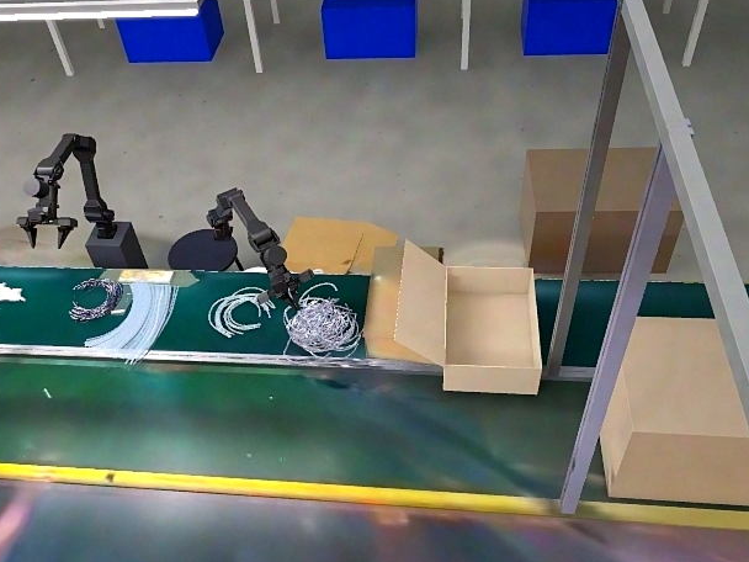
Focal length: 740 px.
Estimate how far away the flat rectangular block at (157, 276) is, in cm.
280.6
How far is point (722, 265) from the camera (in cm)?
88.0
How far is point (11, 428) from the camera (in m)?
2.256
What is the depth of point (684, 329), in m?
1.904
